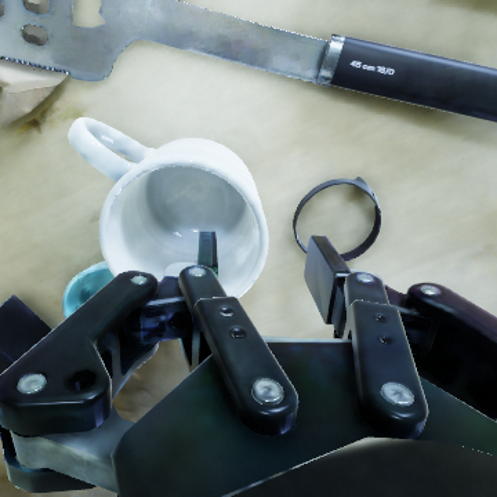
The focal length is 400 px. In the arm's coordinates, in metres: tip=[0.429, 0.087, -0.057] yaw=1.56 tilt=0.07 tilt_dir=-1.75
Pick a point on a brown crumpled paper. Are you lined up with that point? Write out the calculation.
Brown crumpled paper: pixel (18, 84)
Where the gripper would land: (257, 234)
Offset right in the picture ≈ -0.150 m
Offset up in the picture ≈ 0.057 m
Picture right, in the arm's axes = (cos(yaw), sin(yaw)) = (cos(1.56), sin(1.56)) = (0.011, 1.000)
Picture up, in the arm's axes = (-sin(yaw), cos(yaw)) = (-1.000, 0.011)
Move = offset right × picture right + offset up × picture up = -0.150 × (0.011, 1.000) + 0.057 × (-1.000, 0.011) = (-0.059, -0.149) m
Goal = tip + move = (0.429, 0.087) + (-0.059, -0.149) = (0.370, -0.062) m
Distance to move = √((-0.059)² + (-0.149)²) = 0.160 m
Lined up (within 0.02 m)? 0.160 ≥ 0.02, so no
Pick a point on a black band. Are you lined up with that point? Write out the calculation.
Black band: pixel (365, 188)
Where the gripper would land: (257, 234)
Offset right in the picture ≈ 0.073 m
Offset up in the picture ≈ 0.007 m
Picture right, in the arm's axes = (cos(yaw), sin(yaw)) = (cos(1.56), sin(1.56)) = (0.011, 1.000)
Picture up, in the arm's axes = (-sin(yaw), cos(yaw)) = (-1.000, 0.011)
Move = offset right × picture right + offset up × picture up = 0.073 × (0.011, 1.000) + 0.007 × (-1.000, 0.011) = (-0.006, 0.073) m
Goal = tip + move = (0.429, 0.087) + (-0.006, 0.073) = (0.423, 0.160) m
Distance to move = √((-0.006)² + 0.073²) = 0.073 m
Lined up (within 0.02 m)? 0.073 ≥ 0.02, so no
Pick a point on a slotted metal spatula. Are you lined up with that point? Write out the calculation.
Slotted metal spatula: pixel (261, 50)
Where the gripper would land: (257, 234)
Offset right in the picture ≈ -0.001 m
Offset up in the picture ≈ 0.084 m
Picture right, in the arm's axes = (cos(yaw), sin(yaw)) = (cos(1.56), sin(1.56)) = (0.011, 1.000)
Picture up, in the arm's axes = (-sin(yaw), cos(yaw)) = (-1.000, 0.011)
Move = offset right × picture right + offset up × picture up = -0.001 × (0.011, 1.000) + 0.084 × (-1.000, 0.011) = (-0.084, 0.000) m
Goal = tip + move = (0.429, 0.087) + (-0.084, 0.000) = (0.345, 0.087) m
Distance to move = √((-0.084)² + 0.000²) = 0.084 m
Lined up (within 0.02 m)? 0.084 ≥ 0.02, so no
